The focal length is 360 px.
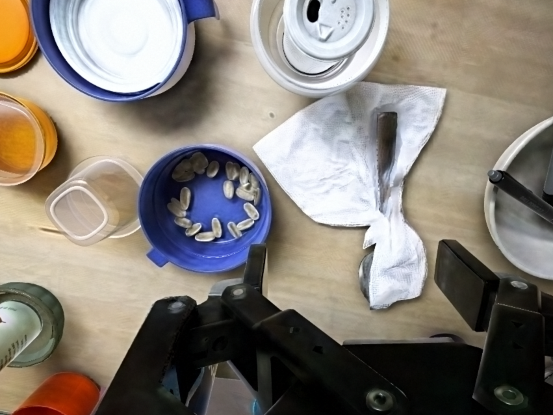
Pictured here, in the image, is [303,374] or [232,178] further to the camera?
[232,178]

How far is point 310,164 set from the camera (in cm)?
32.5

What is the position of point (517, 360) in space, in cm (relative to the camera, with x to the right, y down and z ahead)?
(5.4, 3.4, 8.0)

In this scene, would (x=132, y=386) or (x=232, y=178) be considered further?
(x=232, y=178)

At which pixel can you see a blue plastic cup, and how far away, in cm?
(167,240), 31.7 cm

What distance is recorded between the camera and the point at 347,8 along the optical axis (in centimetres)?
19.3

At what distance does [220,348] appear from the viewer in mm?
114

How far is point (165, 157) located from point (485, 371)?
0.25 m

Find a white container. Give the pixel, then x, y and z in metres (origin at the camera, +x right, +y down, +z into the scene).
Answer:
[325, 15], at (0.026, -0.103, 0.194)

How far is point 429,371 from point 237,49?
28.4 centimetres

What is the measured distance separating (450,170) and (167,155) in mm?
247

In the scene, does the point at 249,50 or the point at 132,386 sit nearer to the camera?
the point at 132,386

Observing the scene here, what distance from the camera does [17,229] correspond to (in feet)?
1.15

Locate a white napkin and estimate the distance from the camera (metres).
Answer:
[346, 192], 0.330 metres

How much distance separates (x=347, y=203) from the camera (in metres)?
0.33

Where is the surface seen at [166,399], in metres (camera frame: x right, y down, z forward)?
(-0.023, 0.041, 0.077)

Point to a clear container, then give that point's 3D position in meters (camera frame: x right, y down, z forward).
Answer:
(99, 196), at (-0.132, -0.008, 0.273)

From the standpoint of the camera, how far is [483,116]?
31.4cm

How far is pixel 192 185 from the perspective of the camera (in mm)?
330

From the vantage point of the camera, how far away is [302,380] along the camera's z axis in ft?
0.27

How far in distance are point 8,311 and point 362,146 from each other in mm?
357
